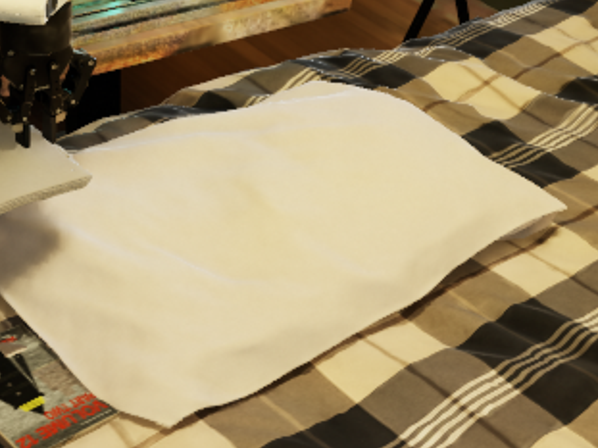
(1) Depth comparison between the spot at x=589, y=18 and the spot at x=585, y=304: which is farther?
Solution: the spot at x=589, y=18
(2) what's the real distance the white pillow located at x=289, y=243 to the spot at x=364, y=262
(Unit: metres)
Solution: ~0.09 m
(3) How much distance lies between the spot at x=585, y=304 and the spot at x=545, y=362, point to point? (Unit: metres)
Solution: ~0.14 m
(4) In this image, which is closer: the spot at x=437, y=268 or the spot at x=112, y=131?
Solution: the spot at x=437, y=268
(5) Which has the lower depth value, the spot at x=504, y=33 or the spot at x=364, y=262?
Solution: the spot at x=364, y=262
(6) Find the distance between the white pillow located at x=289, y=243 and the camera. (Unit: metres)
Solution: ~1.35 m
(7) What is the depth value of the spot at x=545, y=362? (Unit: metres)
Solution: ~1.34 m
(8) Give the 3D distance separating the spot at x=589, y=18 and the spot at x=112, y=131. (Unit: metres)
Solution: ~0.94 m
